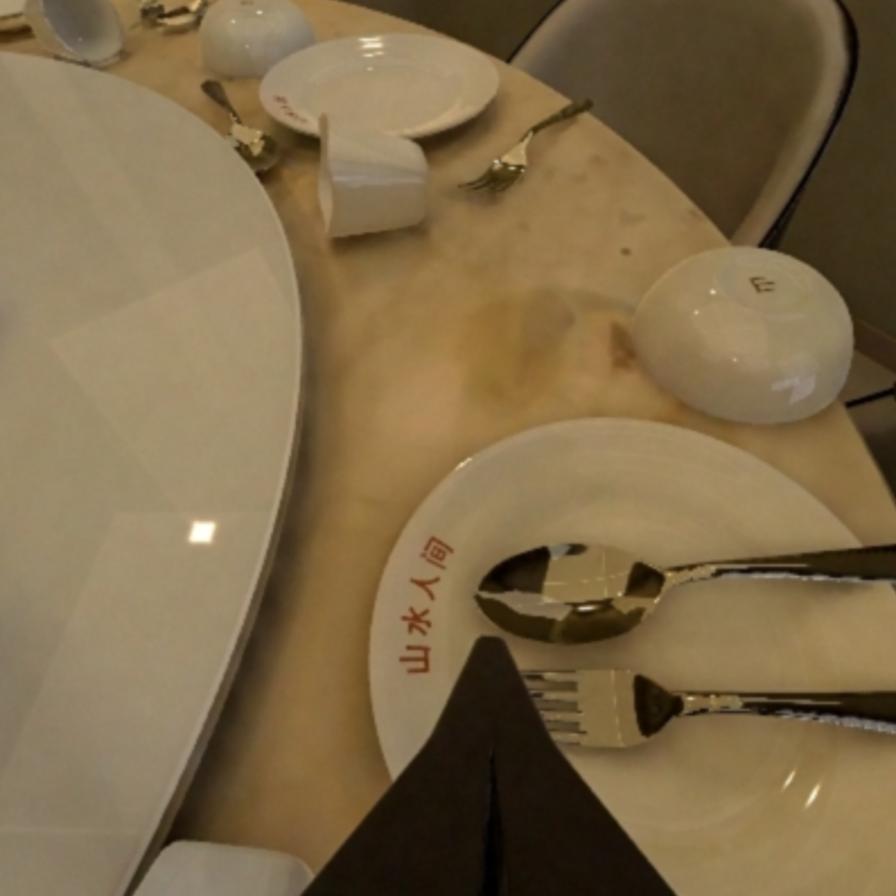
**In the eye-in-hand camera, how far vertically is the silver fork at pixel (601, 691) from the gripper's approach line?
(A) down 9 cm (B) up 9 cm**
(A) down 9 cm

**Tell me the end-effector-frame translation to the white bowl at pixel (784, 337).
(A) right 14 cm, up 1 cm, forward 20 cm (B) left 14 cm, up 1 cm, forward 20 cm**
(A) right 14 cm, up 1 cm, forward 20 cm

**How far does the arm still need to advance before the fingertips are even with the silver fork at pixel (601, 691)?
(A) 5 cm (B) 8 cm**
(B) 8 cm

**gripper has to go right for the silver spoon at pixel (556, 608)?
(A) No (B) Yes**
(B) Yes

**Left or right: where is the silver fork at pixel (601, 691) relative to the jaws?
(A) right (B) left**
(A) right

